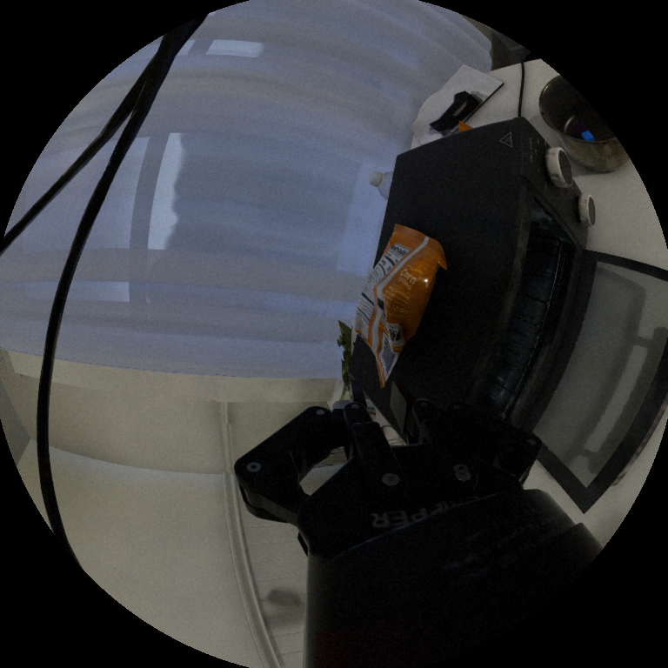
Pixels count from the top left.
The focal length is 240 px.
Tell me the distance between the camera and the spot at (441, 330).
About 20.7 centimetres.
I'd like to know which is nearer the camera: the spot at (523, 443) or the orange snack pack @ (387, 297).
The spot at (523, 443).
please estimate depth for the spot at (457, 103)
About 30.8 centimetres.
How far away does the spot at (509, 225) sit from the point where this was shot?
About 13.6 centimetres.
